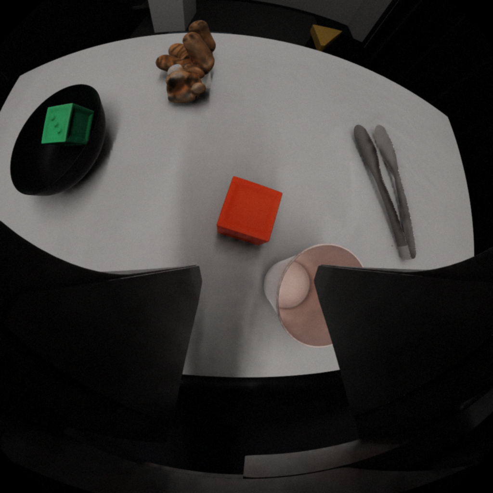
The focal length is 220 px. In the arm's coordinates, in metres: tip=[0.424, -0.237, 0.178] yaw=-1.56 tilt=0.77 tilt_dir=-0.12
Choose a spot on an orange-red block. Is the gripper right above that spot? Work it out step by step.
Orange-red block: pixel (241, 213)
Going straight down, the gripper lands at: (235, 266)
Error right in the image: about 0.002 m
Error up in the image: about 0.054 m
Image right, in the arm's axes = (cos(yaw), sin(yaw)) = (cos(-1.56), sin(-1.56)) = (0.011, -1.000)
Image up, in the arm's axes = (-sin(yaw), cos(yaw)) = (1.000, 0.011)
Move = error right * image right + error up * image up = 0.002 * (0.011, -1.000) + 0.054 * (1.000, 0.011) = (0.054, -0.001) m
Target = tip + move = (0.424, -0.237) + (0.054, -0.001) = (0.478, -0.238) m
Length of the move = sqrt(0.054^2 + (-0.001)^2) = 0.054 m
Lined up (within 0.02 m)? 0.054 >= 0.02, so no
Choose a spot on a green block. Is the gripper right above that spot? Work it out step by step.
Green block: pixel (59, 118)
Going straight down, the gripper lands at: (235, 266)
Error right in the image: about -0.246 m
Error up in the image: about 0.190 m
Image right, in the arm's axes = (cos(yaw), sin(yaw)) = (cos(-1.56), sin(-1.56)) = (0.011, -1.000)
Image up, in the arm's axes = (-sin(yaw), cos(yaw)) = (1.000, 0.011)
Move = error right * image right + error up * image up = -0.246 * (0.011, -1.000) + 0.190 * (1.000, 0.011) = (0.187, 0.248) m
Target = tip + move = (0.424, -0.237) + (0.187, 0.248) = (0.611, 0.011) m
Length of the move = sqrt(0.187^2 + 0.248^2) = 0.311 m
Lined up (within 0.02 m)? 0.311 >= 0.02, so no
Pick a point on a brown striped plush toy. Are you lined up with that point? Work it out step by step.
Brown striped plush toy: pixel (196, 57)
Going straight down, the gripper lands at: (235, 266)
Error right in the image: about -0.063 m
Error up in the image: about 0.284 m
Image right, in the arm's axes = (cos(yaw), sin(yaw)) = (cos(-1.56), sin(-1.56)) = (0.011, -1.000)
Image up, in the arm's axes = (-sin(yaw), cos(yaw)) = (1.000, 0.011)
Move = error right * image right + error up * image up = -0.063 * (0.011, -1.000) + 0.284 * (1.000, 0.011) = (0.283, 0.066) m
Target = tip + move = (0.424, -0.237) + (0.283, 0.066) = (0.707, -0.171) m
Length of the move = sqrt(0.283^2 + 0.066^2) = 0.291 m
Lined up (within 0.02 m)? 0.291 >= 0.02, so no
